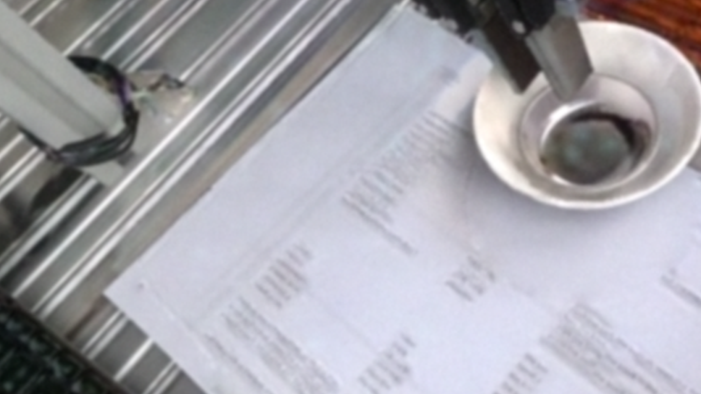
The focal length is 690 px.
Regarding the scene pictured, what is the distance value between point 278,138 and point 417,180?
0.08 metres

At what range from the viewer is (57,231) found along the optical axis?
1.324ft

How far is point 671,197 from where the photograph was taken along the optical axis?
285 millimetres

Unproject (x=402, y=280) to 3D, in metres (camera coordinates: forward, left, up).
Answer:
(0.314, -0.025, -0.038)

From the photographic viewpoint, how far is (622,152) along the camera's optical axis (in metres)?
0.30

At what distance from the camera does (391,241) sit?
12.86 inches

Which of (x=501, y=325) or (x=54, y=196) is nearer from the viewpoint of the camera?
(x=501, y=325)

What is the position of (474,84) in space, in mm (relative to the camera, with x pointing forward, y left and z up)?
(356, -64, 57)

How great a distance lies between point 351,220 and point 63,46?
0.23 metres

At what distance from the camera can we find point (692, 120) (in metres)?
0.27

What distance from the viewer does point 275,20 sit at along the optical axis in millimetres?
431

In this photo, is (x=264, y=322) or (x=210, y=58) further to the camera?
(x=210, y=58)

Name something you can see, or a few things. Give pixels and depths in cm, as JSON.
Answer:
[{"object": "small steel dish", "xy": [553, 142], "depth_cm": 31.5}]

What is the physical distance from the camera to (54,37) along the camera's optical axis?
483 mm

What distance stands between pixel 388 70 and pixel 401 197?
3.10 inches

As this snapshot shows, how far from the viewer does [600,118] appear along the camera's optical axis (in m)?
0.31

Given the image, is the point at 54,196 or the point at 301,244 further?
the point at 54,196

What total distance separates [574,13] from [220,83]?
0.768ft
